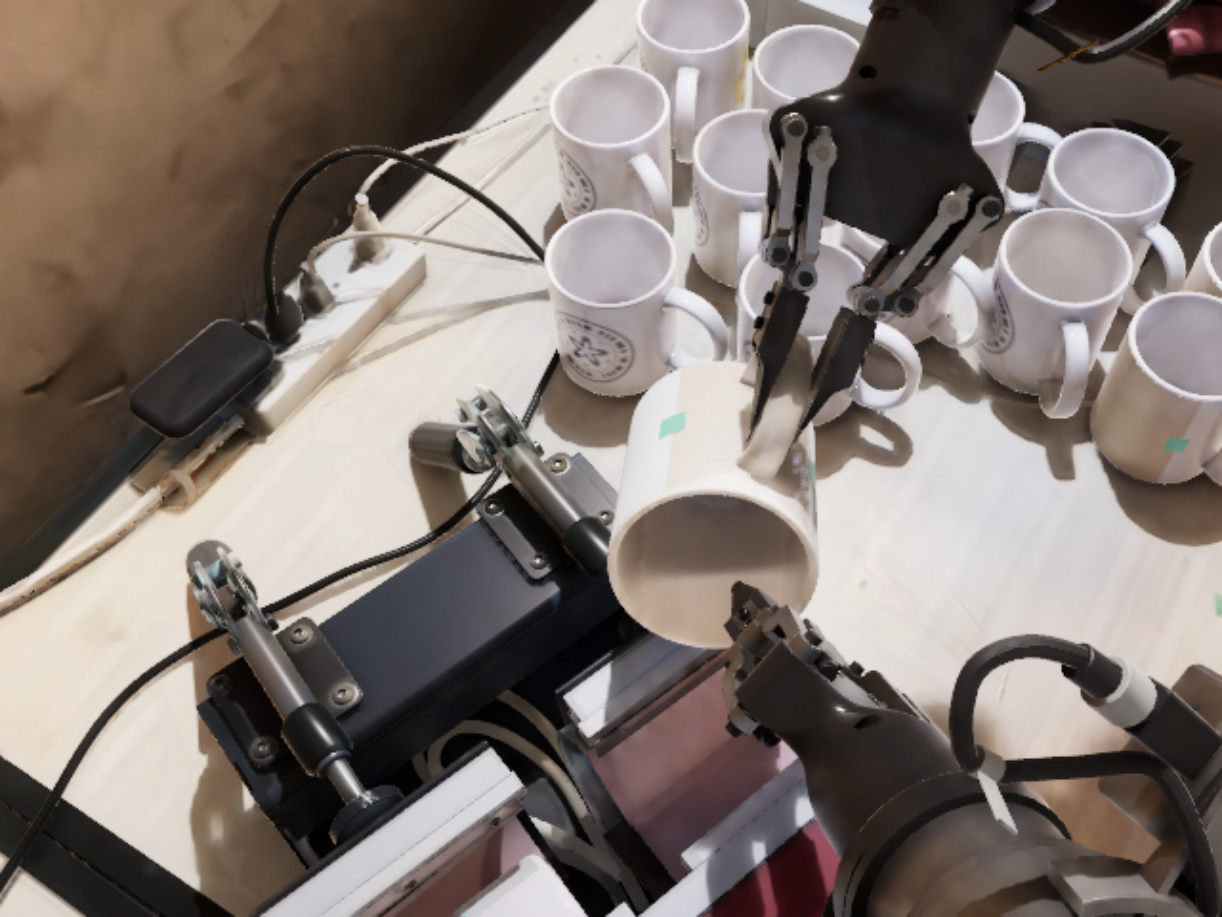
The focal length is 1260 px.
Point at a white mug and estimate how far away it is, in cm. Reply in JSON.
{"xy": [1194, 383], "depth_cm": 84.8}
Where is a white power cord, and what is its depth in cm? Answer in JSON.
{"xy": [27, 585], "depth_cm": 77.8}
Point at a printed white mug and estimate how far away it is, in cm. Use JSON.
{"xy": [615, 293], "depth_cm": 89.5}
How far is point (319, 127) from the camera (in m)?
1.081
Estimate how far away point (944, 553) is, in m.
0.802
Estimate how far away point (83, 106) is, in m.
0.857
